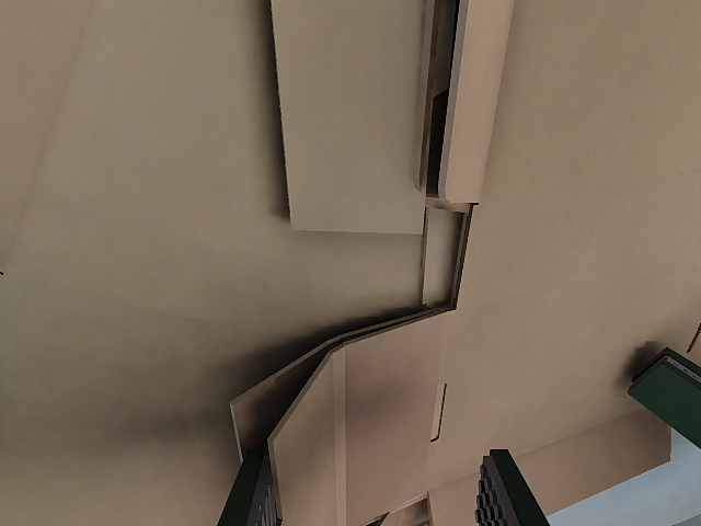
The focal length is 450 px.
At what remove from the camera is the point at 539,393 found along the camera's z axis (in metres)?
0.190

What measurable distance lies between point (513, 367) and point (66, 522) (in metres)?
0.161

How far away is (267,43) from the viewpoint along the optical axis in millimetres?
98

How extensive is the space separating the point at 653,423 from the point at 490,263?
173mm

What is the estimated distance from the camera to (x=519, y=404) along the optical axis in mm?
189

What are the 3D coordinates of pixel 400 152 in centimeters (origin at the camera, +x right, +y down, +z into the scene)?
(1.1, -2.4, 9.8)

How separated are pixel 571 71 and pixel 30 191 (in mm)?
132

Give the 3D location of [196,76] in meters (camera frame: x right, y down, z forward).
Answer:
(-0.033, -0.040, 0.096)

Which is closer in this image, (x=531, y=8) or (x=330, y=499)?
(x=531, y=8)

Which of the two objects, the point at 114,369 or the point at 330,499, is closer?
the point at 114,369

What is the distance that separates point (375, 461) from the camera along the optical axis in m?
0.166

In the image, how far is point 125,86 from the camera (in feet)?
0.304

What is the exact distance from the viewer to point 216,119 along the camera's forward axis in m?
0.102

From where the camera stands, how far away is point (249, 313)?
129 millimetres

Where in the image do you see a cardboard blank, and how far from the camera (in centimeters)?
(324,126), 9.8 centimeters

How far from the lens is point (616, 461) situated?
23.0cm

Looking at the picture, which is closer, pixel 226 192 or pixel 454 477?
pixel 226 192

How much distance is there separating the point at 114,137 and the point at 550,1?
10.4 cm
